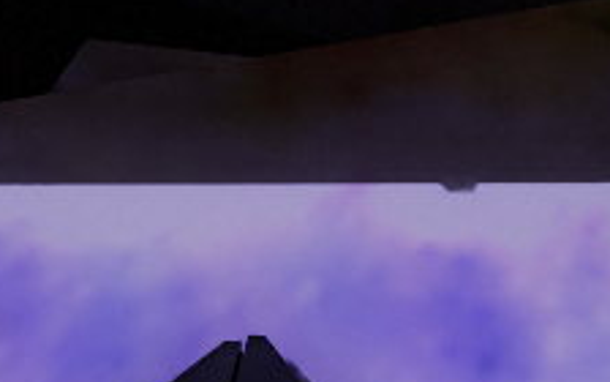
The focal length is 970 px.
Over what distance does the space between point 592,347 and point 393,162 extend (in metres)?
0.036

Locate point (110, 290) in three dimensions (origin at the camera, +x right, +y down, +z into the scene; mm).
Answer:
(-23, 12, 114)

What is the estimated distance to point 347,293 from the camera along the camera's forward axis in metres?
0.113

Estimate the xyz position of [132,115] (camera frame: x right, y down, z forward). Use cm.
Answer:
(-2.4, -1.0, 13.5)

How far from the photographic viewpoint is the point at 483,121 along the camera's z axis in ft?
0.439

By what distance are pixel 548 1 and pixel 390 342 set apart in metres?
0.142

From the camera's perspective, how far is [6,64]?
0.244 metres

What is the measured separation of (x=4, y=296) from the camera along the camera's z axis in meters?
0.113

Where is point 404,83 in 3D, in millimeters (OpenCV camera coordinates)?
(14, -15, 140)

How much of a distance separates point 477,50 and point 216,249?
53 millimetres

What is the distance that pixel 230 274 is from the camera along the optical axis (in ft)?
0.379

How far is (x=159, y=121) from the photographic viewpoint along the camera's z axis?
134 mm

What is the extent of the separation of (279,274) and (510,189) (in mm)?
33

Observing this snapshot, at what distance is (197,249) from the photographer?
11.8 cm

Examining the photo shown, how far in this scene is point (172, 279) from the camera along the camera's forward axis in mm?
115

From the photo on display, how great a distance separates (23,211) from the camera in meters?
0.123

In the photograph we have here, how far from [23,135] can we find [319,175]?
0.133ft
